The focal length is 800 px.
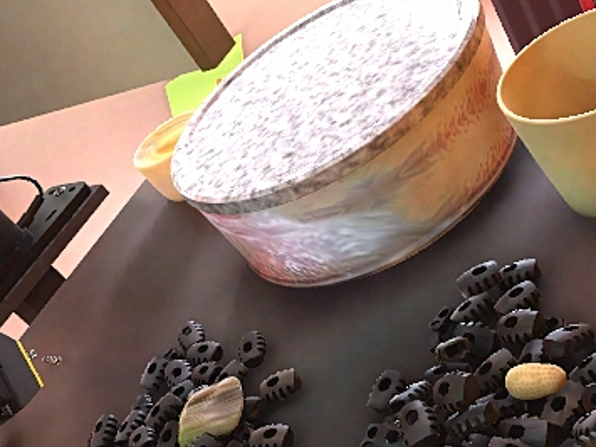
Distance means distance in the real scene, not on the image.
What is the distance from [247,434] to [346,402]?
0.179 feet

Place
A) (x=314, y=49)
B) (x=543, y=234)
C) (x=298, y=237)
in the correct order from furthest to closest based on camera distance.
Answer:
(x=314, y=49)
(x=298, y=237)
(x=543, y=234)

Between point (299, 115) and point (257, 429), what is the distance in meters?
0.170

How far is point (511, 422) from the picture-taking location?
0.308 meters

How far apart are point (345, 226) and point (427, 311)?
6.0 centimetres

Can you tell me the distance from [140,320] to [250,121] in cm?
16.6

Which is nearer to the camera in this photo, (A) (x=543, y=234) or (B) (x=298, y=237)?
(A) (x=543, y=234)

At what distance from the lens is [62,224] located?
0.736 metres

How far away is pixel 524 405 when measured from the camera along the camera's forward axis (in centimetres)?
32.0

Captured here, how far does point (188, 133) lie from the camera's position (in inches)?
20.00

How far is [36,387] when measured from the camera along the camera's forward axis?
505 mm

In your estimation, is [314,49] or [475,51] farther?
[314,49]

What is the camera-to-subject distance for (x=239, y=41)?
7.736 ft

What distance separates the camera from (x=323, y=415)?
38.3cm

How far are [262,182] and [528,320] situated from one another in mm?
149

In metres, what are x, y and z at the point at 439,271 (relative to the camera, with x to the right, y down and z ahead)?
(0.074, 0.025, 0.415)

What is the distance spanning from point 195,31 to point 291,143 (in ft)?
6.254

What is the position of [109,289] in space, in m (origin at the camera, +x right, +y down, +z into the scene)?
(-0.140, 0.050, 0.604)

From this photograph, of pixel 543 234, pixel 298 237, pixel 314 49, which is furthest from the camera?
pixel 314 49

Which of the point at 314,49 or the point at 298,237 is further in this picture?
the point at 314,49

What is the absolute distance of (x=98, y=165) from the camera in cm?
224.3

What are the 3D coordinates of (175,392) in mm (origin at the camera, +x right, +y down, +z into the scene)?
(-69, 95, 448)

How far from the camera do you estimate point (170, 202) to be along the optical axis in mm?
660
